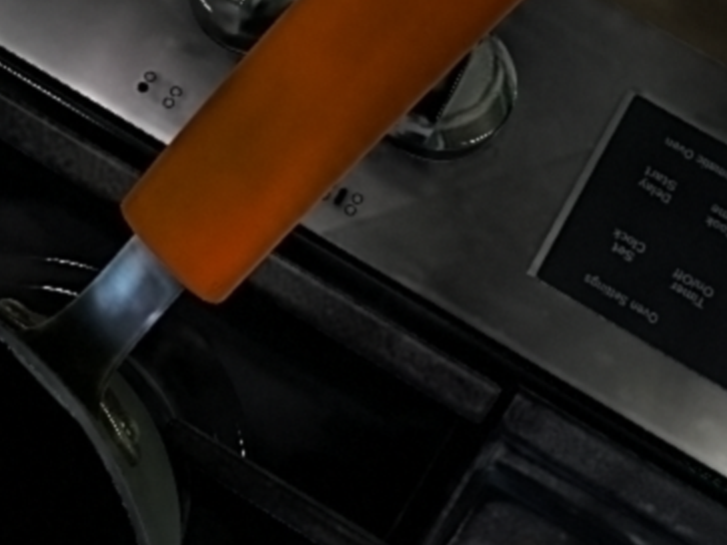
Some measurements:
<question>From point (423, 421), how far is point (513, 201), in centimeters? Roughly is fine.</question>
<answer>Best guess: 8 cm.</answer>
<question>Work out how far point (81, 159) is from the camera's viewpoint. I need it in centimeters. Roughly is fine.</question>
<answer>Approximately 30 cm.</answer>
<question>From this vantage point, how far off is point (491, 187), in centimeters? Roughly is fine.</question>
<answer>Roughly 34 cm from the viewpoint.</answer>
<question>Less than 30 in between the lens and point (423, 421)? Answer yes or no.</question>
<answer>Yes.</answer>
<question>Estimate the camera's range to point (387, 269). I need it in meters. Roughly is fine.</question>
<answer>It's 0.32 m away.</answer>
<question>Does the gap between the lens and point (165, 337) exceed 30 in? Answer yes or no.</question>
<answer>No.</answer>
